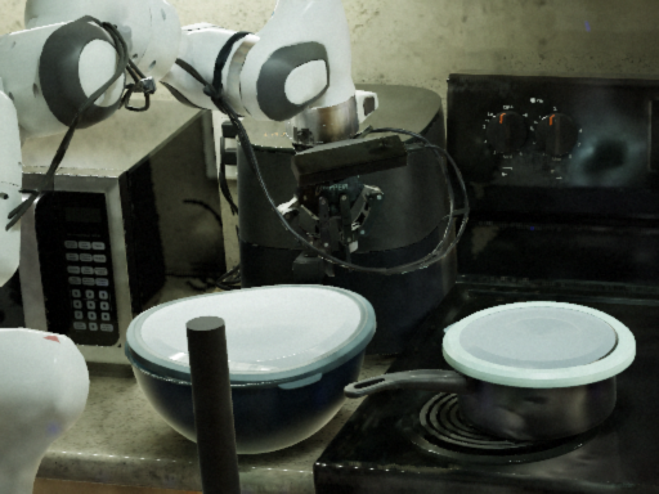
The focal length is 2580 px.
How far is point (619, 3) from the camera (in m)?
3.333
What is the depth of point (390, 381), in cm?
286.5
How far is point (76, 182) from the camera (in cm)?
324.6
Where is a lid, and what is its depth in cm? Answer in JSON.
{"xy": [281, 314], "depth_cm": 310.1}
